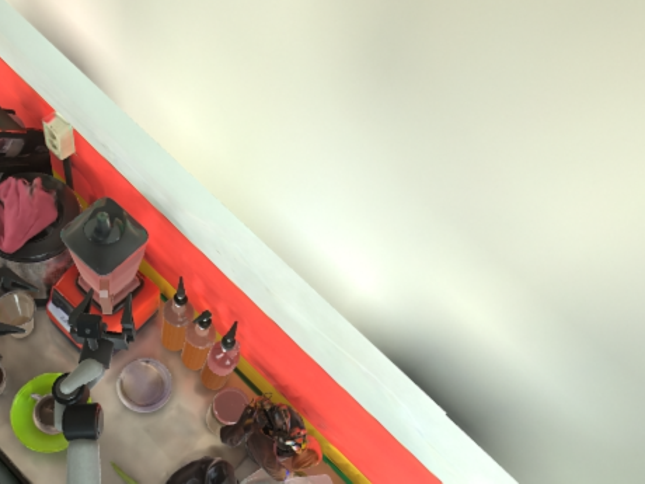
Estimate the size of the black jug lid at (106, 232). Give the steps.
Real span ≈ 13.2 cm
Edges: (80, 259), (127, 212)
Span in the image = sqrt((127 - 80)^2 + (259 - 212)^2) = 66 px
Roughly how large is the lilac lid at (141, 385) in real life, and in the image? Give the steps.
Real span ≈ 13.1 cm
Edges: (116, 385), (172, 385)
Span in the image = 172 - 116 = 56 px
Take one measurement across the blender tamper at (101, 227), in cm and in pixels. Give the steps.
Real span ≈ 7.5 cm
Edges: (85, 222), (121, 235)
Span in the image = sqrt((121 - 85)^2 + (235 - 222)^2) = 38 px
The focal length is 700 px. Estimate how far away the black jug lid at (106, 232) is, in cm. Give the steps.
Distance = focal length * real span / span in the image = 700 * 13.2 / 66 = 140.0 cm
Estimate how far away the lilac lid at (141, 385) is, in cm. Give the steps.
Distance = focal length * real span / span in the image = 700 * 13.1 / 56 = 163.8 cm
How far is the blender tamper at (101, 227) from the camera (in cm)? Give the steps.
Distance = focal length * real span / span in the image = 700 * 7.5 / 38 = 138.2 cm
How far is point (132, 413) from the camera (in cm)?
166.4
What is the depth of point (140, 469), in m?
1.612
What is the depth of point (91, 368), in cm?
124.7
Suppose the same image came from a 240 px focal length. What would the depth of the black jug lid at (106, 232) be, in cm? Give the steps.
Distance = focal length * real span / span in the image = 240 * 13.2 / 66 = 48.0 cm
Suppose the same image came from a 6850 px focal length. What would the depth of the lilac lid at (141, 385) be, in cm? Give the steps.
Distance = focal length * real span / span in the image = 6850 * 13.1 / 56 = 1602.4 cm
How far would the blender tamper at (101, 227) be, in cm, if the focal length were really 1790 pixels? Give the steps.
Distance = focal length * real span / span in the image = 1790 * 7.5 / 38 = 353.3 cm
